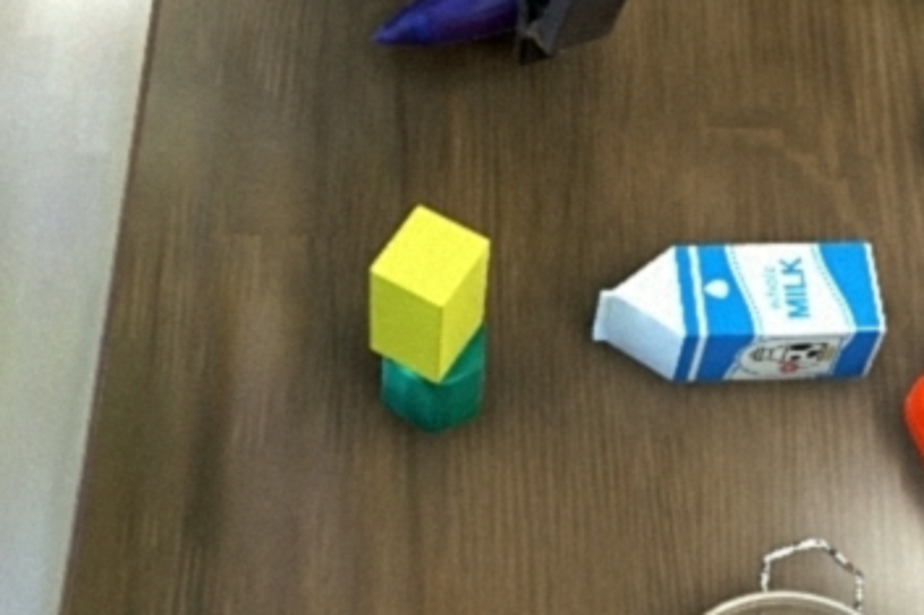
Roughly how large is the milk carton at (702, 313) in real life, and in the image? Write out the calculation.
Real size ≈ 10.9 cm
Endpoints: (596, 316), (882, 308)
Apparent size = √((882 − 596)² + (316 − 308)²) = 286 px
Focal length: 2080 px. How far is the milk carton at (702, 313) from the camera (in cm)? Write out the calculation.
Depth = focal length × real size / apparent size = 2080 × 10.9 / 286 = 79.3 cm
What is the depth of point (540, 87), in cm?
89.1
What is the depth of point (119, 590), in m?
0.751
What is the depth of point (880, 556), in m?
0.773
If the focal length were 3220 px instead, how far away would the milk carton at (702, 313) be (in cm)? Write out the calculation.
Depth = focal length × real size / apparent size = 3220 × 10.9 / 286 = 122.7 cm
